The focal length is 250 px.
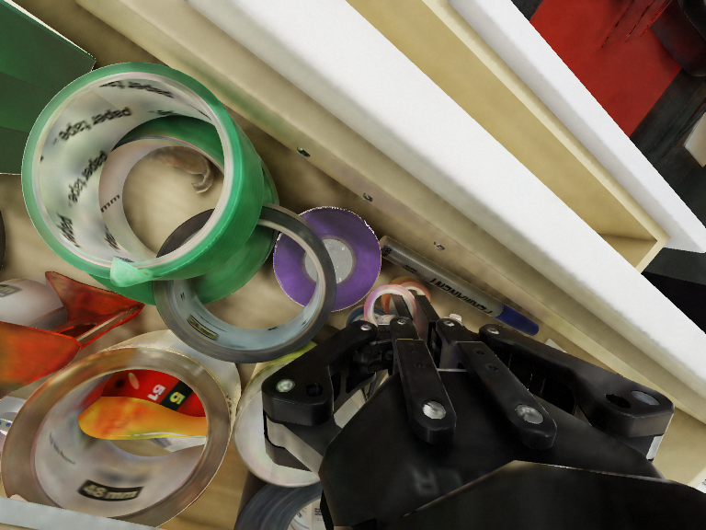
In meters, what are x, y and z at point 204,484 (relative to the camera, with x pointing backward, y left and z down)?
(-0.146, 0.086, 0.127)

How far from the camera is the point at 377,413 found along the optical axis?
0.074 m

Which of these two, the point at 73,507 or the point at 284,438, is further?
the point at 73,507

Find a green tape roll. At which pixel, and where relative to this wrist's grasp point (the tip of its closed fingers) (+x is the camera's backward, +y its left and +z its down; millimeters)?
(78, 132), offset (57, 159, -89)

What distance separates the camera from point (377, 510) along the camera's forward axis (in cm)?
5.1

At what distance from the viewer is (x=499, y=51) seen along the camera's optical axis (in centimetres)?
21.7

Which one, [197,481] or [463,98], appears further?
[463,98]

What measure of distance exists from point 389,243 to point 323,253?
0.057 m

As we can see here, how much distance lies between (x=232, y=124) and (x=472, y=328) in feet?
0.764

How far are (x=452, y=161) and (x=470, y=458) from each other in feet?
0.275

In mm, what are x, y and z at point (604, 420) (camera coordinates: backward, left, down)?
(-76, -76, 47)

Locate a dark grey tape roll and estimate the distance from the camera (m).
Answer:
(172, 301), 0.133 m

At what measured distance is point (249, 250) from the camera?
0.510 ft

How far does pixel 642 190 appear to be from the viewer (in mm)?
263

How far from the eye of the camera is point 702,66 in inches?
35.76

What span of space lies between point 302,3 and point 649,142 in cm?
158.5

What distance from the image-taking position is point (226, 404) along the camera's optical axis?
0.151 metres

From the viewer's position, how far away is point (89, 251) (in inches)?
4.10

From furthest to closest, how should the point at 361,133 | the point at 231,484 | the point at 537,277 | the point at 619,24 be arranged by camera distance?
the point at 619,24
the point at 231,484
the point at 537,277
the point at 361,133
